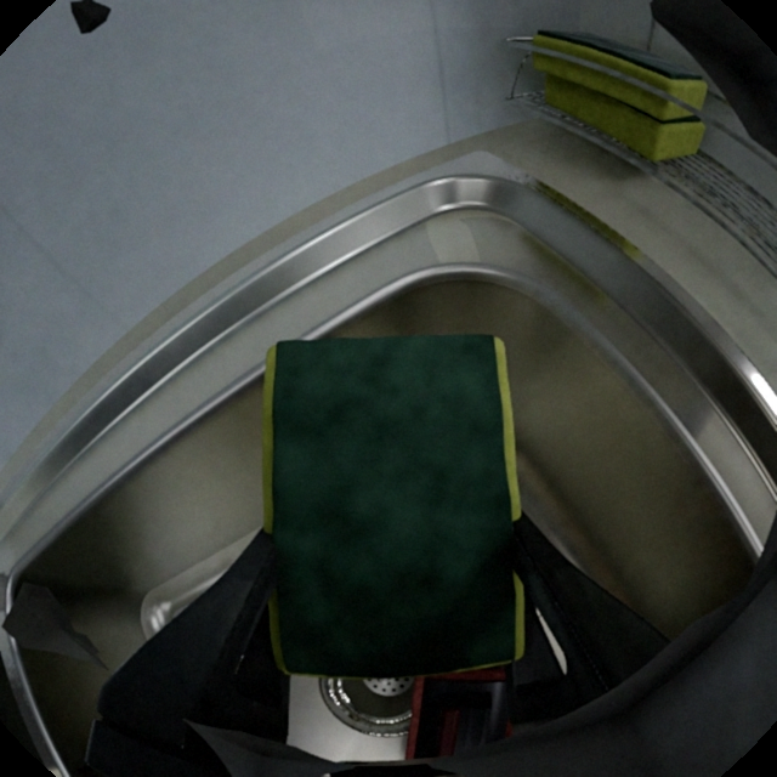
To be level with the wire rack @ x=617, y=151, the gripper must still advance 129 millimetres.
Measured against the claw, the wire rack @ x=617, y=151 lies right.
